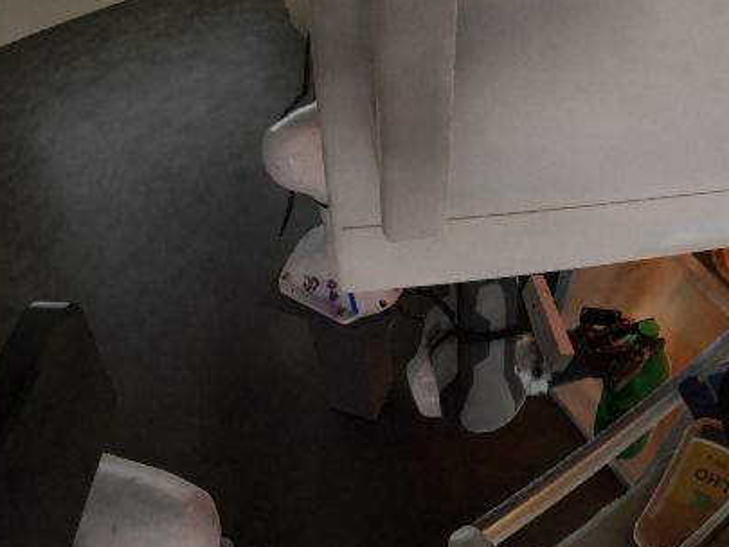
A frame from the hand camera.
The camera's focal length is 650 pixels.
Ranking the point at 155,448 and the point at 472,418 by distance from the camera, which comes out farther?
The point at 155,448.
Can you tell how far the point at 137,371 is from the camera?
1.57 metres.
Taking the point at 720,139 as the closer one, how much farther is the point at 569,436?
1.12 metres.
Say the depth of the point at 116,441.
1.43 metres.
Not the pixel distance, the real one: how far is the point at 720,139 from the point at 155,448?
1.41 metres.
